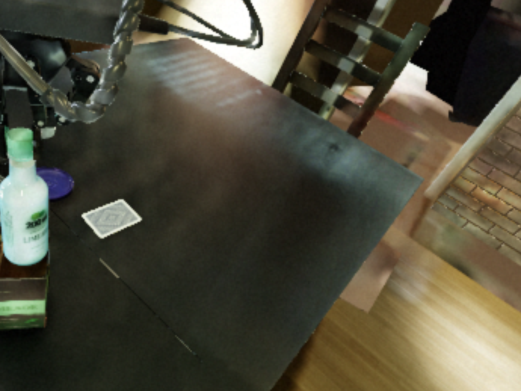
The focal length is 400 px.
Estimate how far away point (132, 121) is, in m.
0.968
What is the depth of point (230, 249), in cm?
73.3
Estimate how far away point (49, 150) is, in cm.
80.8
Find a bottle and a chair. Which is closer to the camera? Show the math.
Bottle: pixel (23, 186), depth: about 39.2 cm
Chair: pixel (363, 113), depth: about 146.7 cm
Compare the depths: 39.2 < 146.7
Answer: bottle
